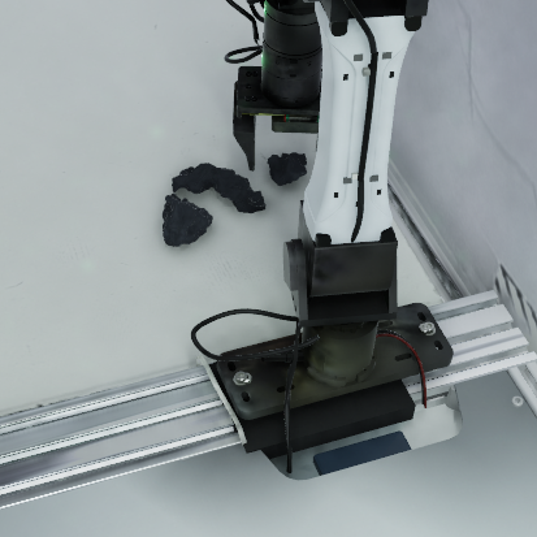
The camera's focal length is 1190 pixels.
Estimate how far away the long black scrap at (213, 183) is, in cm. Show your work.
Physical size ~ 9.3 cm
Edges: (179, 173), (263, 199)
Size in the image = sqrt((263 - 179)**2 + (199 - 173)**2) = 88 px
Depth = focal length * physical size / size in the image = 1190 * 9.3 / 88 = 125.8 cm
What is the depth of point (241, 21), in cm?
141.3
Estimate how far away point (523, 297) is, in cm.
109.0
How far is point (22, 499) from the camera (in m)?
0.964
